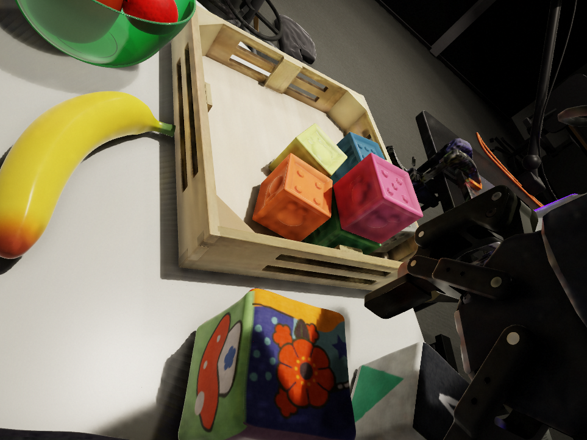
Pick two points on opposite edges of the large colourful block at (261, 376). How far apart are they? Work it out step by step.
Physical size ≈ 9.9 cm
Edges: (190, 364), (349, 392)
Size in the image = sqrt((349 - 190)^2 + (392 - 364)^2) = 161 px
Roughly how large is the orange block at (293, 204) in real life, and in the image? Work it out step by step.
Physical size ≈ 7.3 cm
Edges: (275, 232), (316, 169)
Size in the image = sqrt((316 - 275)^2 + (232 - 169)^2) = 75 px
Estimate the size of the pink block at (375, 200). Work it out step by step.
Physical size ≈ 7.4 cm
Edges: (353, 167), (396, 233)
Size in the image = sqrt((396 - 353)^2 + (233 - 167)^2) = 79 px
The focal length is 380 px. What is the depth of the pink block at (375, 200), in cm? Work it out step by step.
Distance from the camera = focal length * physical size / size in the image = 380 * 7.4 / 79 = 35.6 cm
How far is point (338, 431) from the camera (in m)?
0.207
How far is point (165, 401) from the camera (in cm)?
23.7
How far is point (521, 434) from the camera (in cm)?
14.9
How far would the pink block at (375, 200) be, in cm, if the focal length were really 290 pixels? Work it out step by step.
Distance from the camera = focal length * physical size / size in the image = 290 * 7.4 / 79 = 27.2 cm
